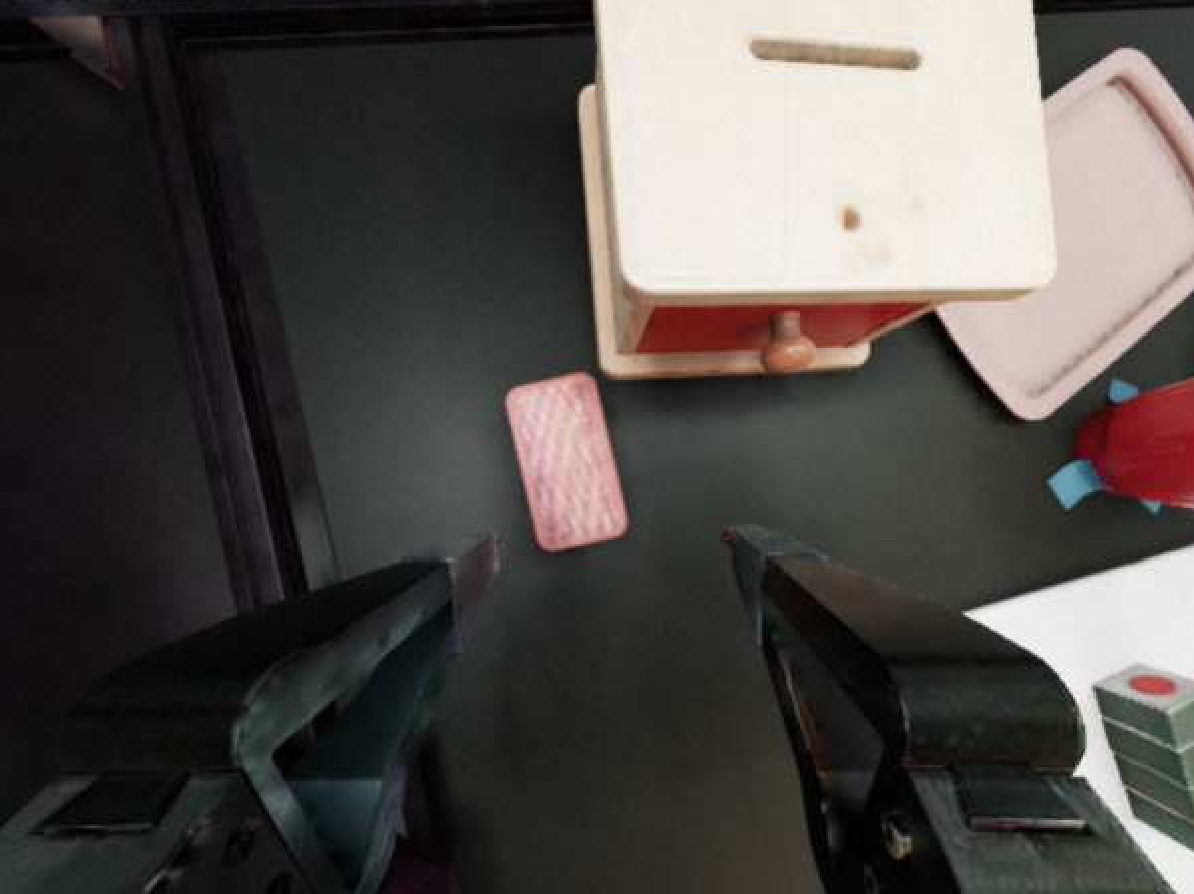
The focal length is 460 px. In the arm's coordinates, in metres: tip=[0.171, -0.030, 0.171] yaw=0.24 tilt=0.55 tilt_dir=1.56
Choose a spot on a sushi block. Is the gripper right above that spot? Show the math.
Sushi block: pixel (1130, 774)
Going straight down, the gripper lands at: (596, 516)
Error right in the image: about 0.310 m
Error up in the image: about -0.153 m
Image right, in the arm's axes = (cos(yaw), sin(yaw)) = (cos(0.24), sin(0.24)) = (0.971, 0.238)
Image up, in the arm's axes = (-sin(yaw), cos(yaw)) = (-0.238, 0.971)
Move = error right * image right + error up * image up = 0.310 * (0.971, 0.238) + (-0.153) * (-0.238, 0.971) = (0.337, -0.075) m
New position = tip + move = (0.171, -0.030) + (0.337, -0.075) = (0.508, -0.105) m
Length of the move = sqrt(0.337^2 + (-0.075)^2) = 0.345 m
Lined up (within 0.02 m)? 0.345 >= 0.02, so no
